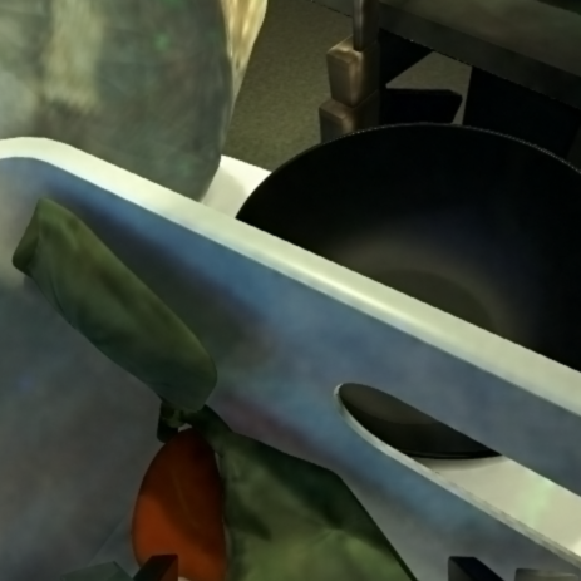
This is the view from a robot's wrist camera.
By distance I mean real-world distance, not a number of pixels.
Measured point to point, the spot at (78,188) and the spot at (126,446) are twelve centimetres apart.
By my estimate, the spot at (159,518) is seventeen centimetres from the camera.
The z-distance from the camera to the spot at (45,353) is sixteen centimetres.
